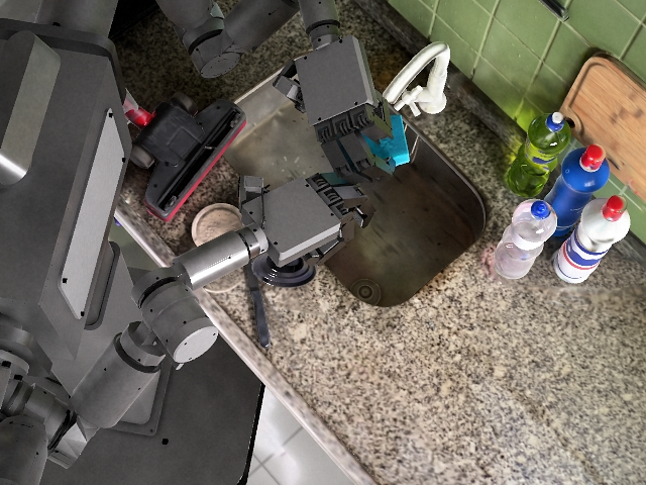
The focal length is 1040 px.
Input: How distant is the white cleaner bottle at <594, 244> from the knife at <260, 318>?
Options: 33 centimeters | 21 centimeters | 80 centimeters | 51 centimeters
Output: 51 centimeters
Input: Tell me how far into the scene the knife at <260, 318> sits, measured from the camera.
Options: 320 centimeters | 160 centimeters
Output: 160 centimeters
Input: quick q: pixel <175, 391> under 100 centimeters from the cam?
Options: No | Yes
Output: No
Input: Judge whether the green dish soap bottle at <536, 161> lies more than 70 centimeters away from the camera.
Options: Yes | No
Output: Yes
Input: How far is the white tap at <433, 93> from me, looking through this camera?
Options: 172 centimeters | 98 centimeters | 533 centimeters | 303 centimeters
Output: 172 centimeters
Input: How far do you reckon the tap spout at <439, 53> is from the clear dish soap bottle at <516, 243>?
Options: 20 centimeters | 12 centimeters | 50 centimeters | 31 centimeters
Output: 31 centimeters
Input: Tell me if the clear dish soap bottle at <516, 243> is nearer to the camera than 100 centimeters.
Options: No | Yes
Output: No
Input: Tell me which of pixel <288, 117> and the tap spout at <439, 53> is more distant from the lens.
Options: the tap spout at <439, 53> | pixel <288, 117>
Output: pixel <288, 117>
